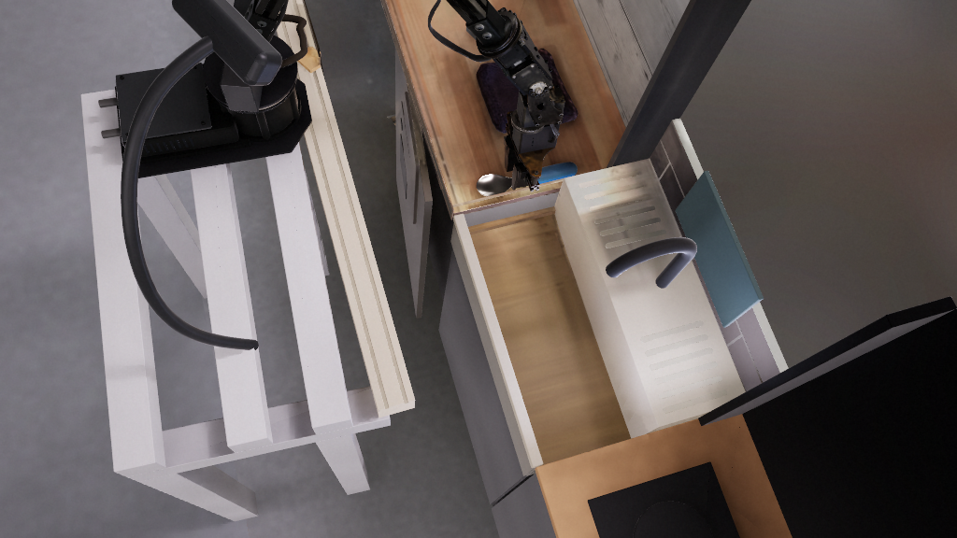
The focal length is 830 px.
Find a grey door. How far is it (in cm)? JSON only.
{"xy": [419, 182], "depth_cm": 108.4}
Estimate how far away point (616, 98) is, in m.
1.09
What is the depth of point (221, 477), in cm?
113.3
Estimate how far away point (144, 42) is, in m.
1.69
